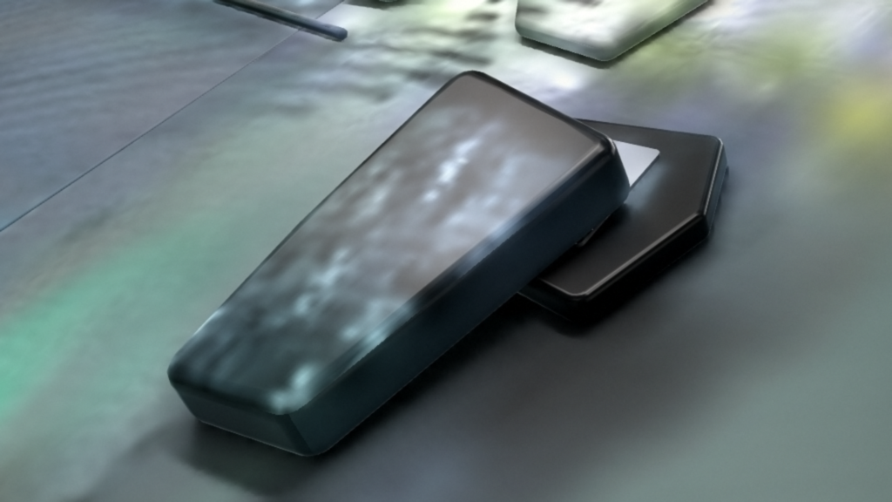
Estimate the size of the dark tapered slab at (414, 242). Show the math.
Physical size ≈ 19.7 cm
Edge pixels: (201, 421), (567, 115)
Size in the image = √((567 - 201)² + (421 - 115)²) = 477 px
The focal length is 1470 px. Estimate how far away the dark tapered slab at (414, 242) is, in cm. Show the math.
Depth = focal length × physical size / size in the image = 1470 × 19.7 / 477 = 60.7 cm
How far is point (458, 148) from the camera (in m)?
0.63
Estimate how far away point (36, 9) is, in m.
1.02
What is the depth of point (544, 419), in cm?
55.3
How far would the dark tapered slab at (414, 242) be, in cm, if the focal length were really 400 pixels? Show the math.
Depth = focal length × physical size / size in the image = 400 × 19.7 / 477 = 16.5 cm
